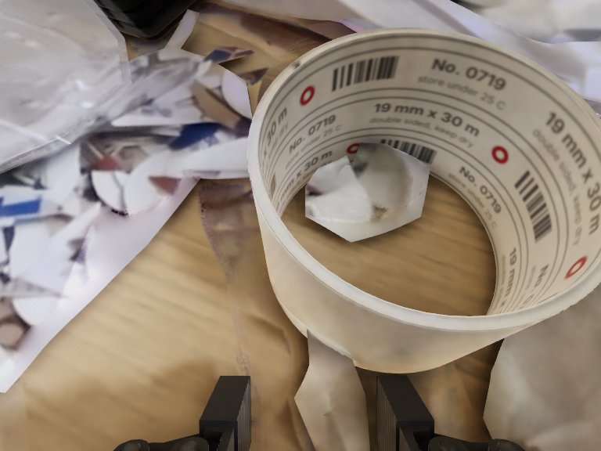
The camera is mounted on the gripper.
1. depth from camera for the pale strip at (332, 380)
Roughly 101 mm from the viewpoint.
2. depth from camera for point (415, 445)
Roughly 69 mm from the viewpoint.
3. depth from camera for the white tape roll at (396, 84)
Roughly 120 mm from the viewpoint.
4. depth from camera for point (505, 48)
Roughly 101 mm from the viewpoint.
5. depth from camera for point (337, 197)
Roughly 129 mm from the viewpoint.
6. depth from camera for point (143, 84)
Roughly 159 mm from the viewpoint.
